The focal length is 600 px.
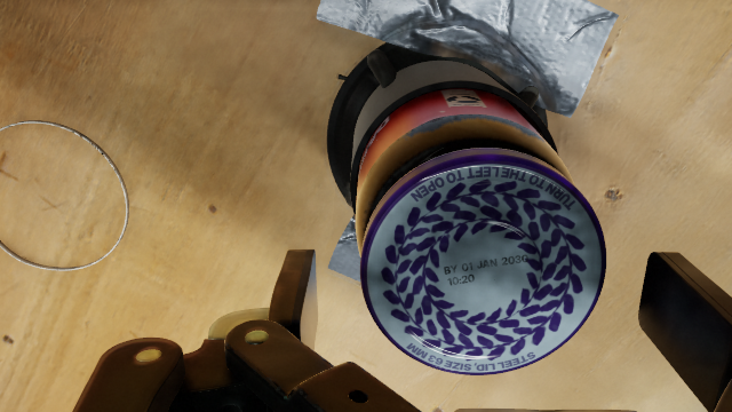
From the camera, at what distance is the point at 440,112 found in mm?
189

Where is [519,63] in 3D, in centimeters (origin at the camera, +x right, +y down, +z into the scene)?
(6.9, -6.4, 27.0)

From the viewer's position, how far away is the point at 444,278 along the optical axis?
163 mm

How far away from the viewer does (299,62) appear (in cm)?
27.7

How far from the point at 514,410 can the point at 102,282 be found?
10.91 inches

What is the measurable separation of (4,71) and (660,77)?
0.994 feet

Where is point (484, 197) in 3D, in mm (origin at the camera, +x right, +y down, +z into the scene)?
(30, -2, 154)

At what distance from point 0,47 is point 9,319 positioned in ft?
0.481

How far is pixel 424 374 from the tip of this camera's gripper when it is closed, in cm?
18.3

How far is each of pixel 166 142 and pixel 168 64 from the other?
0.037 metres

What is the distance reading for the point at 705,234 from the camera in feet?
0.989

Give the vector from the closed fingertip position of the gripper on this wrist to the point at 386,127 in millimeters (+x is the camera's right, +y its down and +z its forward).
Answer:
(-22, -42, 42)

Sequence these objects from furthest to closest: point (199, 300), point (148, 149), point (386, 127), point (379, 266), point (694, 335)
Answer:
point (199, 300)
point (148, 149)
point (386, 127)
point (379, 266)
point (694, 335)

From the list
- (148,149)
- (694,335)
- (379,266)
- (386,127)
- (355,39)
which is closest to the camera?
(694,335)

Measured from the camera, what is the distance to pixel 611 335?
32.3 centimetres

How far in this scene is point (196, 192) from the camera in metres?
0.301

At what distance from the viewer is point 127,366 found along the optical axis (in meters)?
0.102

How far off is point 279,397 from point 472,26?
0.693 ft

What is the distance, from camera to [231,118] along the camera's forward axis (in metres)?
0.287

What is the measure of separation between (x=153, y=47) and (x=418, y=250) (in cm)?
18.1

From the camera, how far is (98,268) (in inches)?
12.48

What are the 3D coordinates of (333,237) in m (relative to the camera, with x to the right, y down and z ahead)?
(-0.017, 0.016, 0.307)

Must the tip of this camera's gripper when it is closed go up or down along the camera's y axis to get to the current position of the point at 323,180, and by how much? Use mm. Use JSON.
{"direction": "up", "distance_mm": 28}

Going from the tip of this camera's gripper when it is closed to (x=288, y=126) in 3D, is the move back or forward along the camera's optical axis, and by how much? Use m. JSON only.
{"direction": "forward", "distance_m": 0.118}

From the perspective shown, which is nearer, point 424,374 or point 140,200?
point 140,200

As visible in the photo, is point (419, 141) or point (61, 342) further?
point (61, 342)

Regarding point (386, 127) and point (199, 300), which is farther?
point (199, 300)
